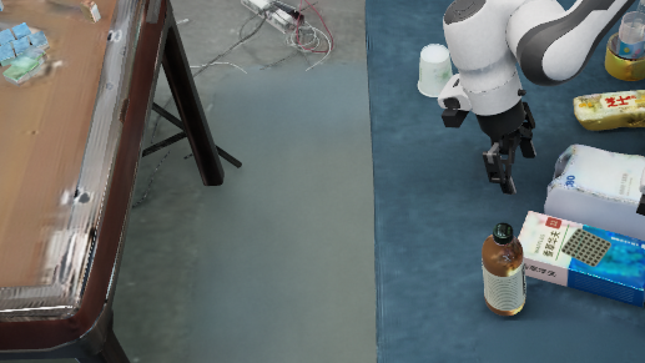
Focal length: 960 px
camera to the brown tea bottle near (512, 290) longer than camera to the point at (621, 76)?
No
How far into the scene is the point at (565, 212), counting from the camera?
159 cm
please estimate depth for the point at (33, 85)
205 cm
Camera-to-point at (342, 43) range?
316 cm
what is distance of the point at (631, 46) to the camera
180 cm
